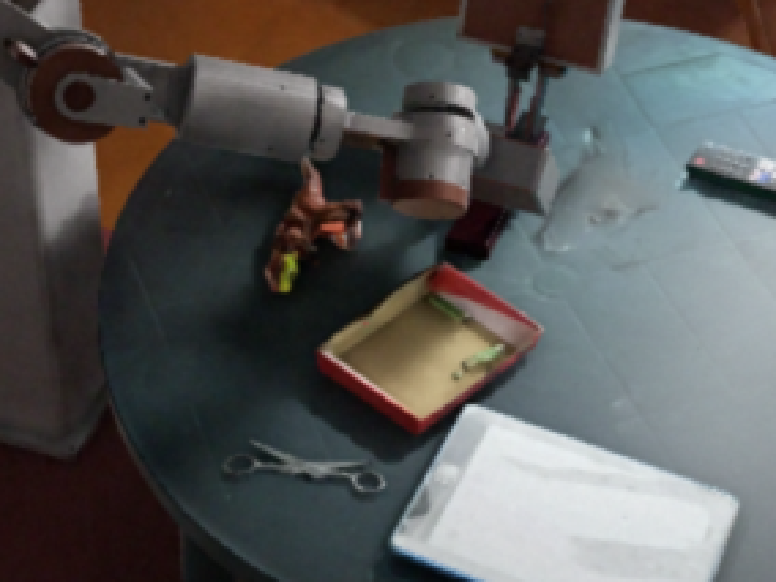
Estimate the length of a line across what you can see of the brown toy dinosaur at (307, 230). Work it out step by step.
True span ≈ 7.8 cm
Edge pixels: (281, 221), (357, 248)
Span in pixels = √((357 - 281)² + (248 - 221)²) = 81 px
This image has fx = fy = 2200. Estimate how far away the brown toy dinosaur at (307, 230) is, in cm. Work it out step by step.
Depth = focal length · true span / span in pixels = 2200 · 7.8 / 81 = 211.9 cm
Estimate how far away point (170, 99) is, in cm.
180.4
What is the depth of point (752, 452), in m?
1.95
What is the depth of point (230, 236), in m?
2.15
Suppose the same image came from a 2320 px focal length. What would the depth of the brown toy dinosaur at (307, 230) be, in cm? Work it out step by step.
Depth = focal length · true span / span in pixels = 2320 · 7.8 / 81 = 223.4 cm
